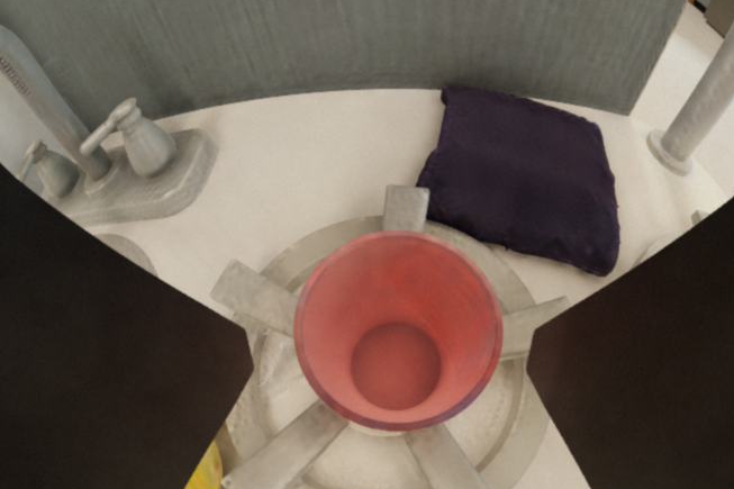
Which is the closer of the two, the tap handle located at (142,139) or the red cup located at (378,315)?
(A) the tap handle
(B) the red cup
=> B
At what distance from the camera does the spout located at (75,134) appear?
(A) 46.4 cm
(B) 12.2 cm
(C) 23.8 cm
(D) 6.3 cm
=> B
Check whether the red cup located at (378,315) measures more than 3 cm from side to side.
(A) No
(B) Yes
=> B
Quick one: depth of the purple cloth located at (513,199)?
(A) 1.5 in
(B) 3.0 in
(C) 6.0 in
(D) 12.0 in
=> C
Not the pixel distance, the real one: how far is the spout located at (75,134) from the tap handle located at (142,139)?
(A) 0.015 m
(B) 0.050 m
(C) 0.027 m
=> B
